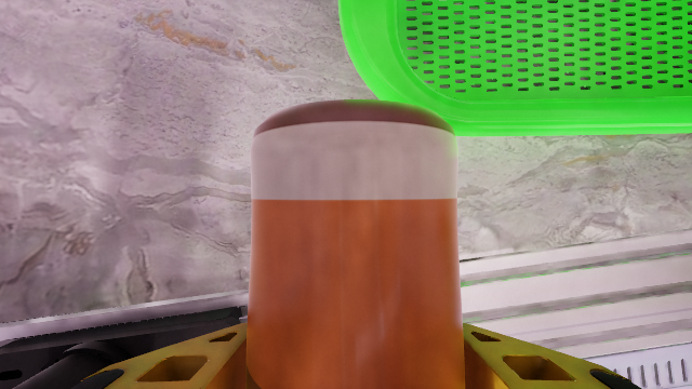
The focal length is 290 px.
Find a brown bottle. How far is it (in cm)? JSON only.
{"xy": [354, 196], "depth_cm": 5.3}
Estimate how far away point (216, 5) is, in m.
0.220
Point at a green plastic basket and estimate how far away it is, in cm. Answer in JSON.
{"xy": [364, 25], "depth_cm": 12.1}
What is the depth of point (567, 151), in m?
0.224
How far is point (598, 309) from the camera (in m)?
0.227
